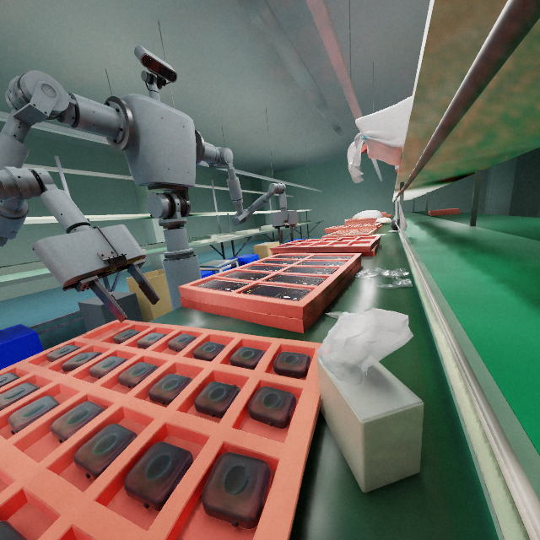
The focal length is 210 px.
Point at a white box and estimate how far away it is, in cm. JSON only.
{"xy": [380, 413], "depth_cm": 15.6}
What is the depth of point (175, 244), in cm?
98.5
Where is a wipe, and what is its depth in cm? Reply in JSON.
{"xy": [370, 332], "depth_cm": 14.9}
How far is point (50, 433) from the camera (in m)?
0.24
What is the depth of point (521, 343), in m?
0.28
